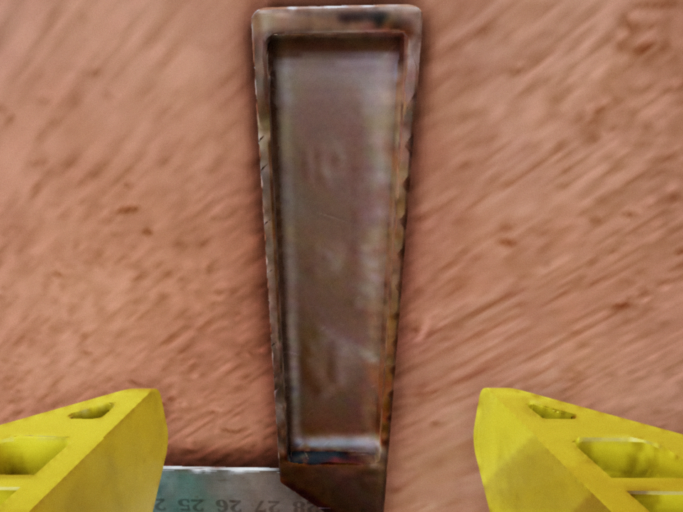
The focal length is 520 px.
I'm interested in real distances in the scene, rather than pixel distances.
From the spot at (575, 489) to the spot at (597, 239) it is 58 millimeters.
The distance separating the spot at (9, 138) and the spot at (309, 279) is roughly 62 millimeters.
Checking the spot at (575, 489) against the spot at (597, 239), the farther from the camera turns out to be the spot at (597, 239).
